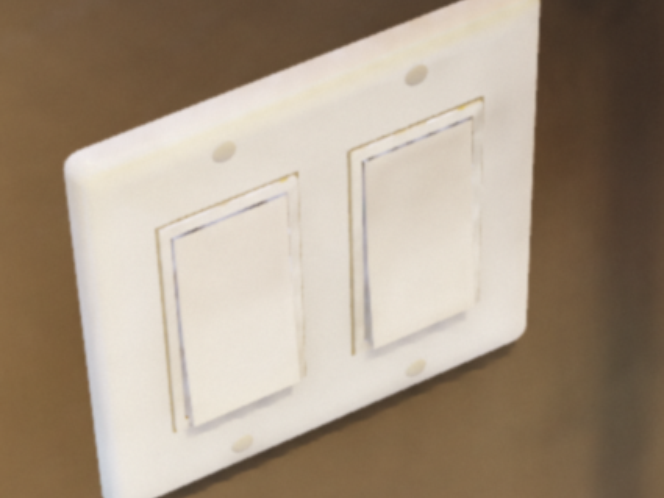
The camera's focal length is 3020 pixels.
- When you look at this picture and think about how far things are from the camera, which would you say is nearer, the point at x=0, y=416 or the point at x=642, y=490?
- The point at x=0, y=416 is closer.
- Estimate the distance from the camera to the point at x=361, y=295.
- I'd estimate 67.7 cm.
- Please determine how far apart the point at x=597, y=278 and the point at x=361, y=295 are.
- They're about 8.0 cm apart.
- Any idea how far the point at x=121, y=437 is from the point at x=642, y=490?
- About 19.2 cm.
